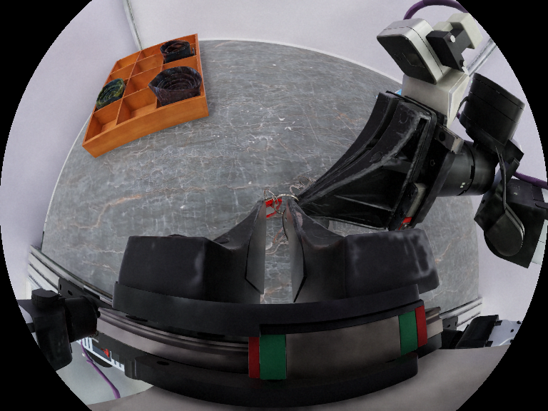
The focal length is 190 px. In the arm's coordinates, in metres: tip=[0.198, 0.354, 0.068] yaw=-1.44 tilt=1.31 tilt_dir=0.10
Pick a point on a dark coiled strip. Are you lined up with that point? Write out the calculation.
Dark coiled strip: pixel (166, 87)
Spot straight below the gripper: (273, 201)
Error right in the picture ≈ -0.182 m
Error up in the picture ≈ 0.235 m
Picture right, in the arm's axes = (cos(yaw), sin(yaw)) = (cos(-1.44), sin(-1.44)) = (0.130, -0.991)
Picture up, in the arm's axes = (-sin(yaw), cos(yaw)) = (0.991, 0.130)
Move = error right × picture right + error up × picture up = -0.182 × (0.130, -0.991) + 0.235 × (0.991, 0.130) = (0.209, 0.211) m
Target = tip + move = (0.198, 0.354) + (0.209, 0.211) = (0.407, 0.565) m
Length of the move = √(0.209² + 0.211²) = 0.297 m
Lined up (within 0.02 m)? 0.297 ≥ 0.02, so no
